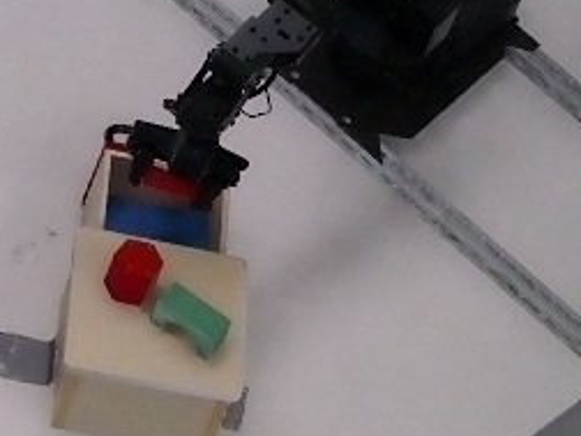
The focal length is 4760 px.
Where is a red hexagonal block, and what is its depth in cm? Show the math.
Position in the image: (127, 282)
Edges: (121, 301), (145, 242)
Apparent size = sqrt((145 - 121)**2 + (301 - 242)**2) = 64 px
Physical size ~ 5.4 cm
Depth = focal length * physical size / apparent size = 4760 * 5.4 / 64 = 401.6 cm
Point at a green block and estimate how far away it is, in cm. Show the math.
Position in the image: (204, 328)
Edges: (159, 298), (222, 343)
Apparent size = sqrt((222 - 159)**2 + (343 - 298)**2) = 77 px
Physical size ~ 6.5 cm
Depth = focal length * physical size / apparent size = 4760 * 6.5 / 77 = 401.8 cm
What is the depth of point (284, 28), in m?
3.925
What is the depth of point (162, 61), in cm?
431.8
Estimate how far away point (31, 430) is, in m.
4.042
